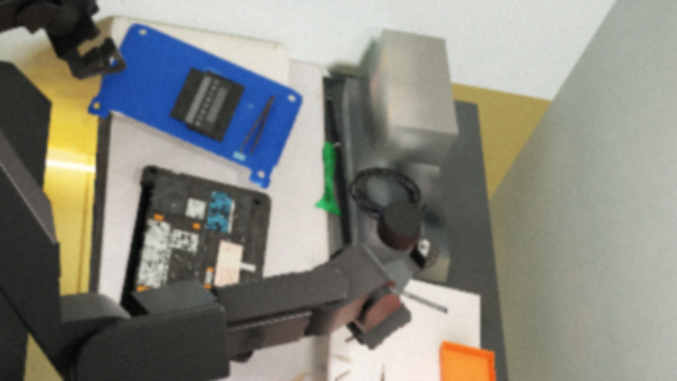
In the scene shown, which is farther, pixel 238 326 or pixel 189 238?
pixel 189 238

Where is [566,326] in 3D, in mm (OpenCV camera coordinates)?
(323, 194, 2169)

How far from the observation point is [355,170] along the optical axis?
2.084m

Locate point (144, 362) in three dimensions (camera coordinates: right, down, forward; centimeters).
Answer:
(-19.9, 17.6, 154.9)

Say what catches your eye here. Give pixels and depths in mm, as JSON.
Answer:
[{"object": "orange tray", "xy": [458, 362], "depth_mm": 1926}, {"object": "black laptop component", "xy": [207, 117], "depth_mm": 2086}, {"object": "black cable", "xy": [377, 170], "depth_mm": 2081}, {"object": "grey box", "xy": [410, 104], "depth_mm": 2080}, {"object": "blue bottom cover", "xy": [140, 84], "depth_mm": 2085}, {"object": "white laptop", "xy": [266, 63], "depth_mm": 2187}]

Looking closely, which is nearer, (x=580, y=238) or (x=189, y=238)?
(x=189, y=238)

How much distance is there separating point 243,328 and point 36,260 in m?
0.240

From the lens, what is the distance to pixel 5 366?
1.885 metres

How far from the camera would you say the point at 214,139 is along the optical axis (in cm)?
207.1

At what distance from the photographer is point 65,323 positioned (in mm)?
1526

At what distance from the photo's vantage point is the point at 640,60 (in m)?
2.073

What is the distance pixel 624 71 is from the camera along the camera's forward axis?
2116 mm

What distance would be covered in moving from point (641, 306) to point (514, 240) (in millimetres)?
478

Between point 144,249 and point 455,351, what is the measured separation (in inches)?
16.49

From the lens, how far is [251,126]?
2102mm

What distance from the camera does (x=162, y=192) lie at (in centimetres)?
200.7

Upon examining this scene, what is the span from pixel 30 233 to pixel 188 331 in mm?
194
